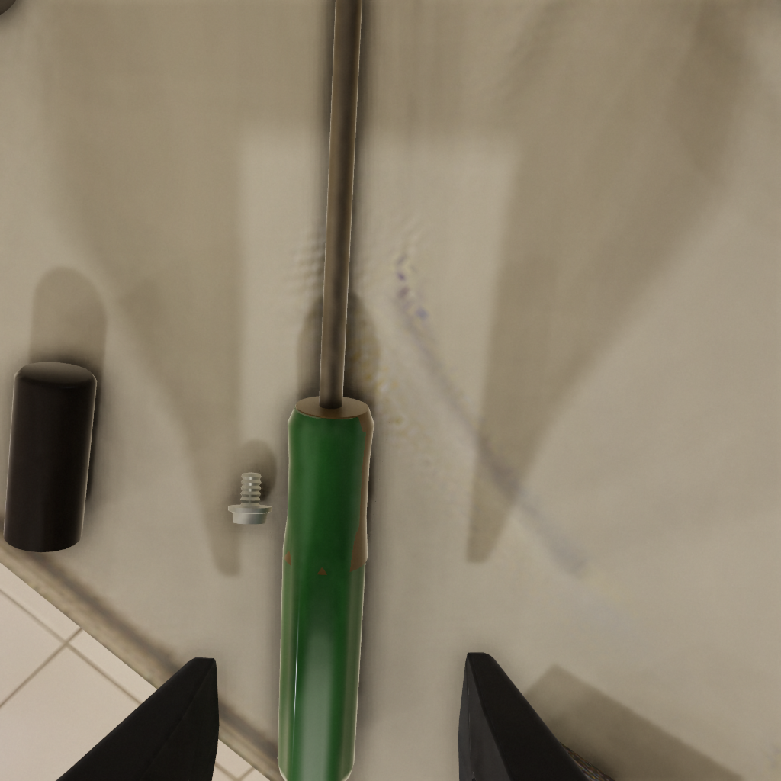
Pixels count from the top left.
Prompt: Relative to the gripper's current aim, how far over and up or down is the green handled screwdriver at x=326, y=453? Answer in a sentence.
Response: Lining up the fingers on the green handled screwdriver at x=326, y=453 means moving them 0.001m to the left and 0.032m up.

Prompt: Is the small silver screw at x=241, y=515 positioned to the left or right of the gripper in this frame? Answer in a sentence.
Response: Measured against the claw, the small silver screw at x=241, y=515 lies left.

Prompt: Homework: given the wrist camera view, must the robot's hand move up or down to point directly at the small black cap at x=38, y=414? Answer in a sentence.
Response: As shown by the wrist cam, the gripper reaches the small black cap at x=38, y=414 in aim by moving up.

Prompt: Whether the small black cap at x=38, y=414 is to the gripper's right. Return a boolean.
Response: false

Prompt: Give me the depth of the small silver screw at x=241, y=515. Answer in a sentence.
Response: Seen from the camera, the small silver screw at x=241, y=515 lies at a depth of 0.111m.

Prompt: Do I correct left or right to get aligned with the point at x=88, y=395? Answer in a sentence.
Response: To center on the point at x=88, y=395, the arm must translate left.

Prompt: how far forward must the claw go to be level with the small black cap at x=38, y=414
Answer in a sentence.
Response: Counting only the direction the gripper points, the small black cap at x=38, y=414 is ahead of the jaw tips by 0.008m.

